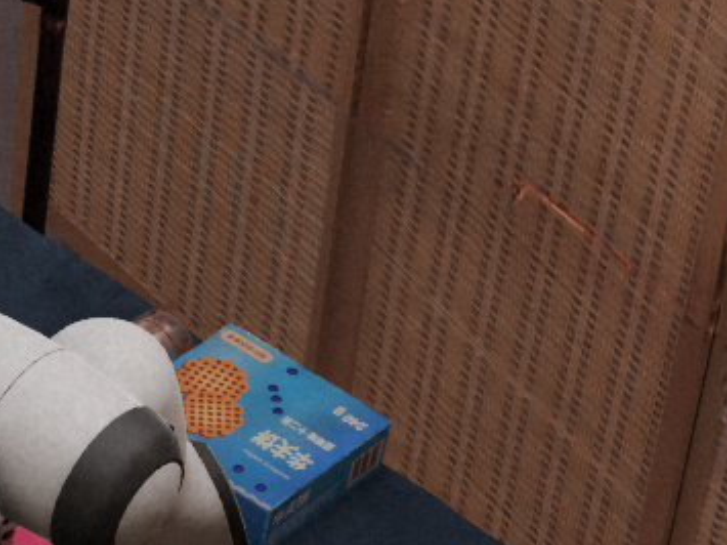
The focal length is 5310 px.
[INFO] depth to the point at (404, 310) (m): 4.9
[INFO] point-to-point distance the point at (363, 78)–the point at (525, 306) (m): 0.3
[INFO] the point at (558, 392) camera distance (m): 4.8
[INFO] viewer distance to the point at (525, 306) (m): 4.8
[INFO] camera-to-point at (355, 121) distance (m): 4.9
